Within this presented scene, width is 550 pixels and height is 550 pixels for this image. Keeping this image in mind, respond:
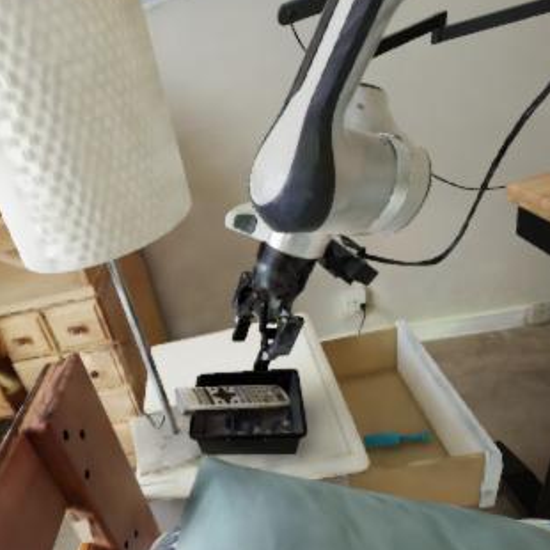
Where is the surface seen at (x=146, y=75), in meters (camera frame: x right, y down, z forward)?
(-0.133, -0.177, 0.499)

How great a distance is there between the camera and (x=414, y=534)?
55.1 centimetres

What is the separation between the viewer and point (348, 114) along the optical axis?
0.589m

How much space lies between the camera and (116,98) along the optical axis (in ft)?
1.514

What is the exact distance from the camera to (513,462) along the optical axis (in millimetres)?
1343

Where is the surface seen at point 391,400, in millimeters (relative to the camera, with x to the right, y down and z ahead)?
(219, 278, 1055)

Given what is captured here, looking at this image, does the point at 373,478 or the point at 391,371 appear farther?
the point at 391,371

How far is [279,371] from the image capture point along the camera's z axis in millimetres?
823

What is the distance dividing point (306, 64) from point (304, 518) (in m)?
0.454

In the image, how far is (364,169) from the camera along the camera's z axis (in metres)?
0.512

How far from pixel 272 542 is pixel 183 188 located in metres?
0.409

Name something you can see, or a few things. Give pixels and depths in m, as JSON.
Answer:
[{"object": "silver remote control", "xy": [197, 405], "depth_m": 0.697}, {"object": "table lamp", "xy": [93, 167], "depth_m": 0.457}, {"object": "black tray", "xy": [279, 444], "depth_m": 0.688}]

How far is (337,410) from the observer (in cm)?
79.4

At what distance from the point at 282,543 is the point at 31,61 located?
52.9 centimetres

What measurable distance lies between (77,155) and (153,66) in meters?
0.127

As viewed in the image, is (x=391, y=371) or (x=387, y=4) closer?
(x=387, y=4)

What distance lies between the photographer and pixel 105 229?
478mm
